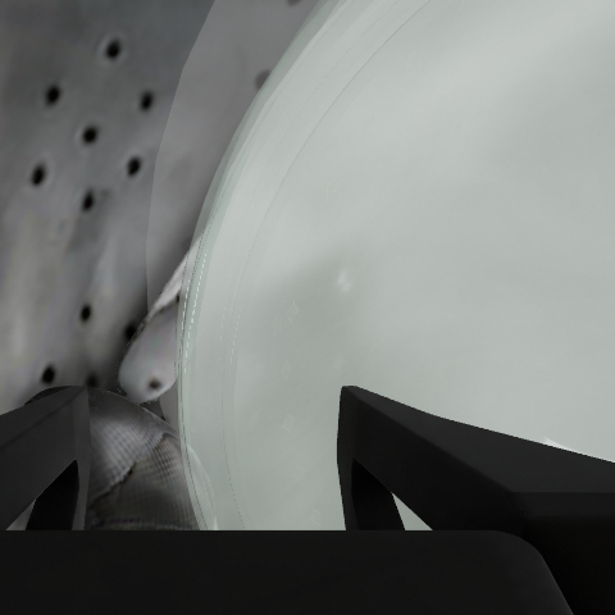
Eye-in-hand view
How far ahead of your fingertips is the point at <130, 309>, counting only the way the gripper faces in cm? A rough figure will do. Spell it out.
five centimetres

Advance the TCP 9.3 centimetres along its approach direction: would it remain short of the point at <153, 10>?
no

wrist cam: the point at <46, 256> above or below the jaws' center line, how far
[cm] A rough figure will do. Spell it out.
two centimetres up

